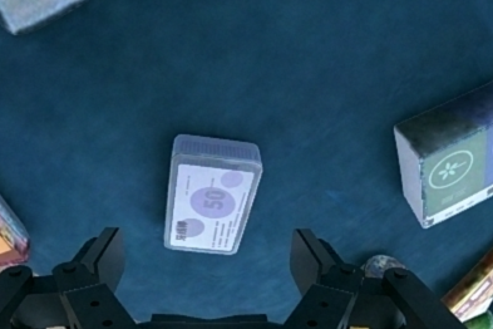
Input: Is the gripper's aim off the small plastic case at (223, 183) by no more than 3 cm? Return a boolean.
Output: true
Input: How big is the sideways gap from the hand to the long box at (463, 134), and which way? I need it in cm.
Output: 16.4 cm right
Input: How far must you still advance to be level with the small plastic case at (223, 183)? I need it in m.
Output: 0.069 m
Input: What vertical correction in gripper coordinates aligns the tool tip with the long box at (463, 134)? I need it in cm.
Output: 5.0 cm up
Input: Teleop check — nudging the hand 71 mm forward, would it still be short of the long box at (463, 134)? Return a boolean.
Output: false
